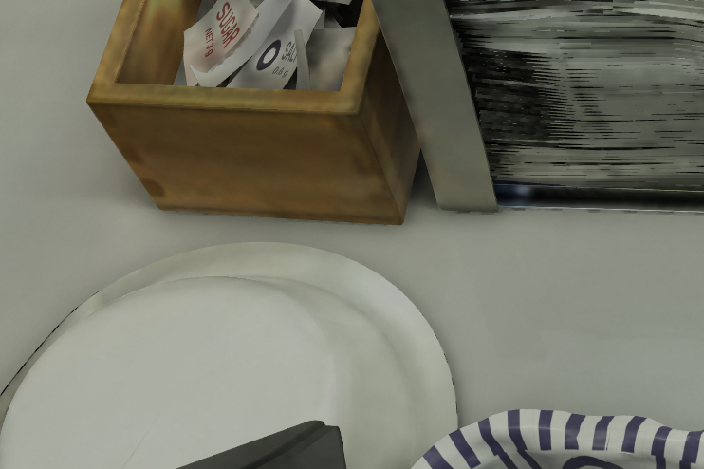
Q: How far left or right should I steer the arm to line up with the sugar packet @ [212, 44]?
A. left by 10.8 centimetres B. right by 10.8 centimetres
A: A
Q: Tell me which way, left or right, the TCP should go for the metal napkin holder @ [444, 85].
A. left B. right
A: A
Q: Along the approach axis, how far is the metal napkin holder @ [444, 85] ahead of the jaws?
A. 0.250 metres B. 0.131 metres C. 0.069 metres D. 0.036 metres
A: A
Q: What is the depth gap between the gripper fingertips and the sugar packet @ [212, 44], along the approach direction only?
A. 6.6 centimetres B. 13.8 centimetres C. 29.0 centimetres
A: C
